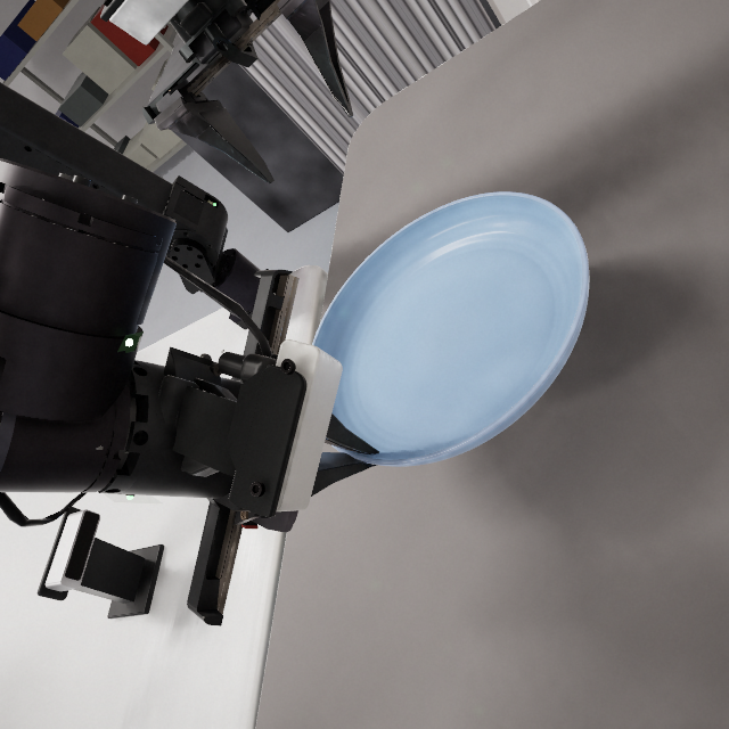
(1) Please identify which of the point at (128,710) and the blue plate at pixel (467,278) is nearest the camera. Answer in JSON.
Solution: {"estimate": "blue plate at pixel (467,278)"}
(2) distance camera the point at (490,64)
Give it in inches. Round it. Answer in JSON.
Solution: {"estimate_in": 26}
(3) Which of these two is further from the camera: the point at (345,224), the point at (260,294)? Answer in JSON.
Solution: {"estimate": "point at (345,224)"}
(4) How far is the point at (721,641) located from the point at (474,279) in inches? Round it. Answer in JSON.
Solution: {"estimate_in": 9}
(5) For this photo, is the point at (721,641) or the point at (60,170) closer to the camera? Answer in JSON.
Solution: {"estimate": "point at (721,641)"}
